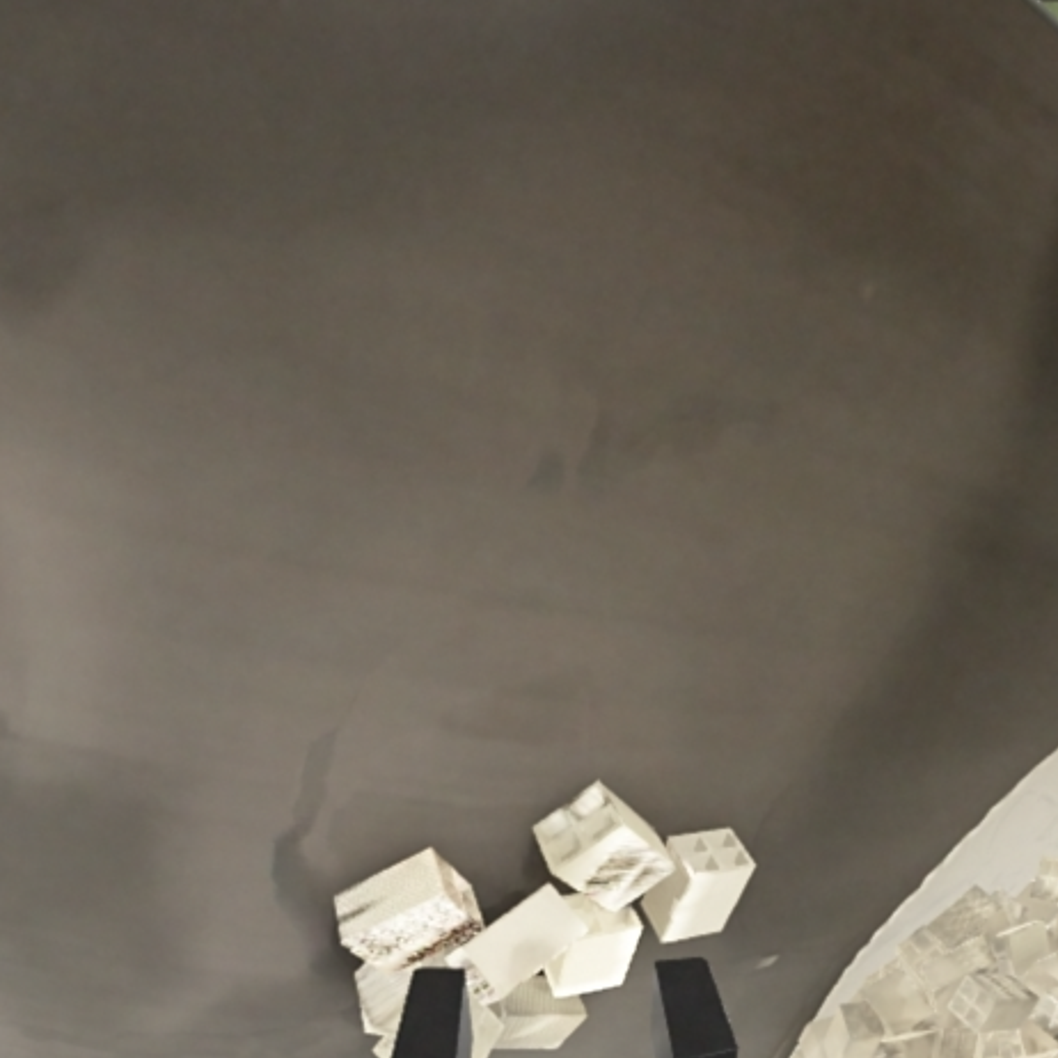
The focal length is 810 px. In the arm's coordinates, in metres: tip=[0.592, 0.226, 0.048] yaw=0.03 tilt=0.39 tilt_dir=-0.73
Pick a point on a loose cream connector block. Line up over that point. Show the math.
Loose cream connector block: at (617, 864)
Going straight down, the gripper lands at: (468, 761)
Error right in the image ≈ 0.026 m
Error up in the image ≈ -0.024 m
Image right, in the arm's axes = (cos(yaw), sin(yaw)) = (cos(0.03), sin(0.03)) = (1.000, 0.030)
Image up, in the arm's axes = (-sin(yaw), cos(yaw)) = (-0.030, 1.000)
Move = error right × image right + error up × image up = 0.026 × (1.000, 0.030) + (-0.024) × (-0.030, 1.000) = (0.027, -0.023) m
Target = tip + move = (0.592, 0.226) + (0.027, -0.023) = (0.619, 0.203) m
Distance to move = √(0.027² + (-0.023)²) = 0.035 m
Lined up to begin with (within 0.02 m)? 0.035 ≥ 0.02, so no
